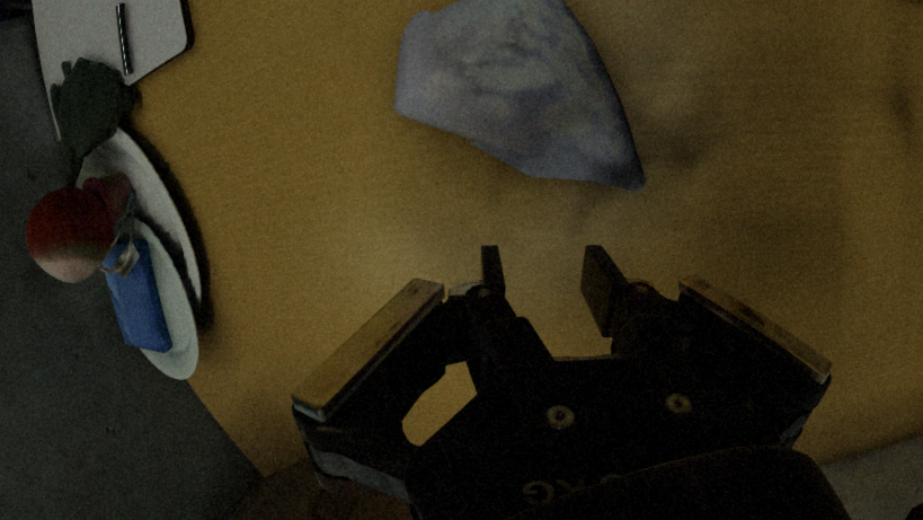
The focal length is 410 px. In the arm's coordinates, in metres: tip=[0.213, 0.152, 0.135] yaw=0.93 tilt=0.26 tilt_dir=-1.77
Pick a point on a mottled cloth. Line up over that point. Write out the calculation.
Mottled cloth: at (456, 58)
Spot straight below the gripper: (547, 224)
Offset right in the image ~ -0.042 m
Offset up in the image ~ 0.083 m
Image right, in the arm's axes = (cos(yaw), sin(yaw)) = (cos(0.93), sin(0.93)) = (0.598, 0.802)
Image up, in the arm's axes = (-sin(yaw), cos(yaw)) = (-0.802, 0.598)
Move = offset right * image right + offset up * image up = -0.042 * (0.598, 0.802) + 0.083 * (-0.802, 0.598) = (-0.092, 0.016) m
Target = tip + move = (0.213, 0.152) + (-0.092, 0.016) = (0.121, 0.168) m
Distance to move = sqrt((-0.092)**2 + 0.016**2) = 0.093 m
Already lined up (within 0.02 m)? 0.093 >= 0.02, so no
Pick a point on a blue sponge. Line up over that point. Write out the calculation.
Blue sponge: at (143, 301)
Spot straight below the gripper: (547, 224)
Offset right in the image ~ -0.360 m
Offset up in the image ~ -0.105 m
Image right, in the arm's axes = (cos(yaw), sin(yaw)) = (cos(0.93), sin(0.93)) = (0.598, 0.802)
Image up, in the arm's axes = (-sin(yaw), cos(yaw)) = (-0.802, 0.598)
Move = offset right * image right + offset up * image up = -0.360 * (0.598, 0.802) + (-0.105) * (-0.802, 0.598) = (-0.131, -0.352) m
Target = tip + move = (0.213, 0.152) + (-0.131, -0.352) = (0.082, -0.200) m
Distance to move = sqrt((-0.131)**2 + (-0.352)**2) = 0.376 m
Already lined up (within 0.02 m)? 0.376 >= 0.02, so no
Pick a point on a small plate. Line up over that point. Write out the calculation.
Small plate: at (179, 329)
Spot straight below the gripper: (547, 224)
Offset right in the image ~ -0.327 m
Offset up in the image ~ -0.138 m
Image right, in the arm's axes = (cos(yaw), sin(yaw)) = (cos(0.93), sin(0.93)) = (0.598, 0.802)
Image up, in the arm's axes = (-sin(yaw), cos(yaw)) = (-0.802, 0.598)
Move = offset right * image right + offset up * image up = -0.327 * (0.598, 0.802) + (-0.138) * (-0.802, 0.598) = (-0.085, -0.345) m
Target = tip + move = (0.213, 0.152) + (-0.085, -0.345) = (0.128, -0.193) m
Distance to move = sqrt((-0.085)**2 + (-0.345)**2) = 0.355 m
Already lined up (within 0.02 m)? 0.355 >= 0.02, so no
